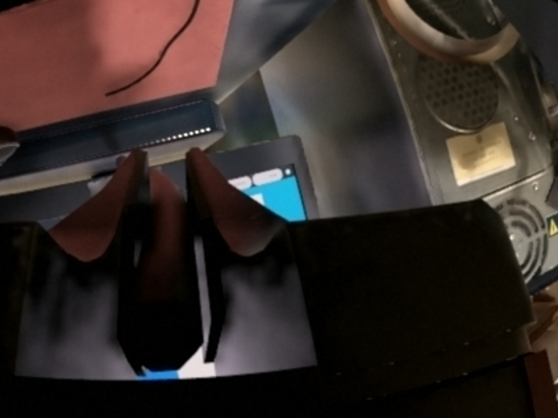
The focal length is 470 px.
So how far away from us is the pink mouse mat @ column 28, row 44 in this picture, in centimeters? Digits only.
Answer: 20.6
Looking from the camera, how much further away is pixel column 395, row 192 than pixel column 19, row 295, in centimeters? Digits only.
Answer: 38.7
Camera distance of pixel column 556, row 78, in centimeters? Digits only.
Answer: 20.4
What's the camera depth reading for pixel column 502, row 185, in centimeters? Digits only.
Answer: 36.4
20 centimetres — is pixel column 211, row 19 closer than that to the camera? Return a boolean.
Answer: False
